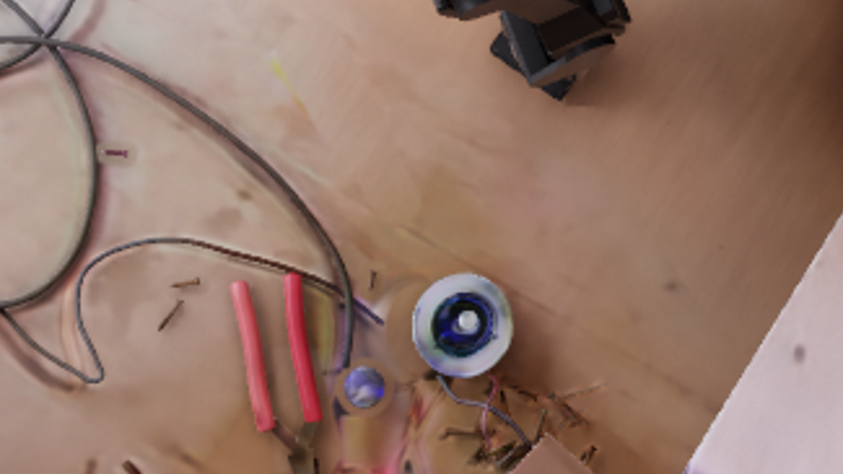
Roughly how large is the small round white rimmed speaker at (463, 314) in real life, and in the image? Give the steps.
Actual size ≈ 7.4 cm
Edge pixels: (463, 275), (463, 378)
Size in the image = 378 − 275 = 103 px
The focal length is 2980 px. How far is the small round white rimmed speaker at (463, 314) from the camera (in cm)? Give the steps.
Depth = focal length × actual size / size in the image = 2980 × 7.4 / 103 = 214.1 cm
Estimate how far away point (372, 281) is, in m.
2.165
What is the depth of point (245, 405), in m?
2.146
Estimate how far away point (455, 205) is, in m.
2.183
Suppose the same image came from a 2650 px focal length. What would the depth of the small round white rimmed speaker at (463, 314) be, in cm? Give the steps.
Depth = focal length × actual size / size in the image = 2650 × 7.4 / 103 = 190.4 cm
